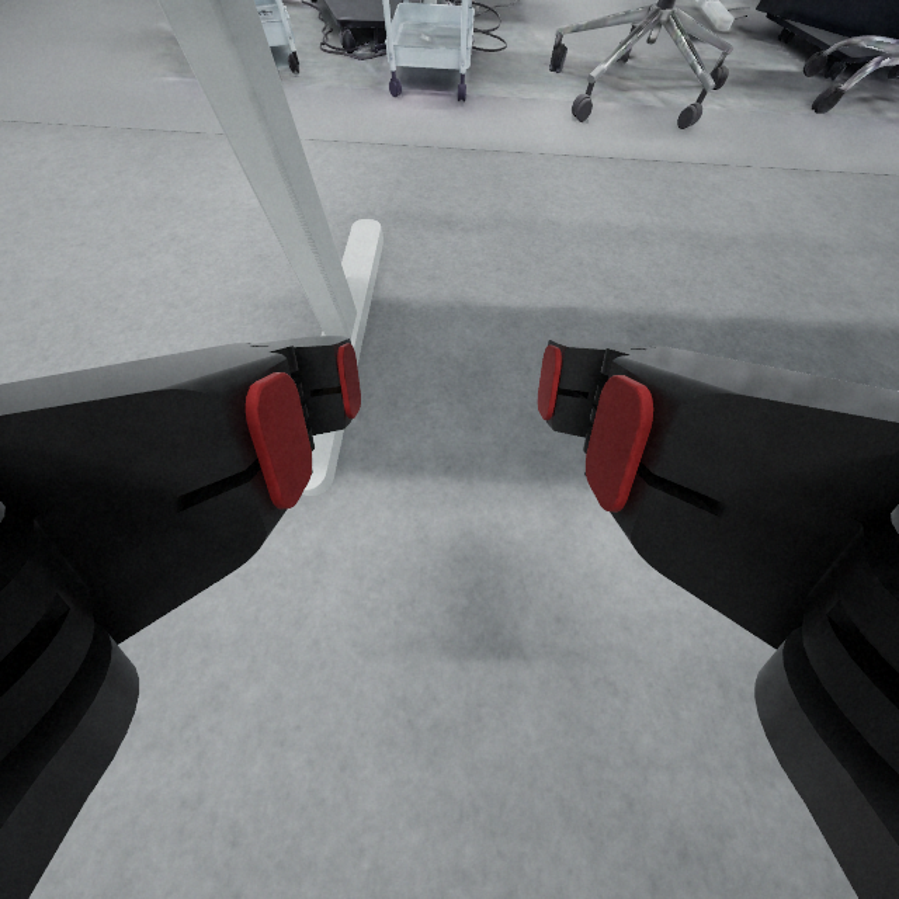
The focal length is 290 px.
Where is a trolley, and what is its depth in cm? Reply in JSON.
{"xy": [455, 42], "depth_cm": 103.1}
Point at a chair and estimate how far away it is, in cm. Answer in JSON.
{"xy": [649, 21], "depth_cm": 89.5}
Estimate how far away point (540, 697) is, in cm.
38.6
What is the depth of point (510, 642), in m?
0.409
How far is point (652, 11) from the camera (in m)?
0.899
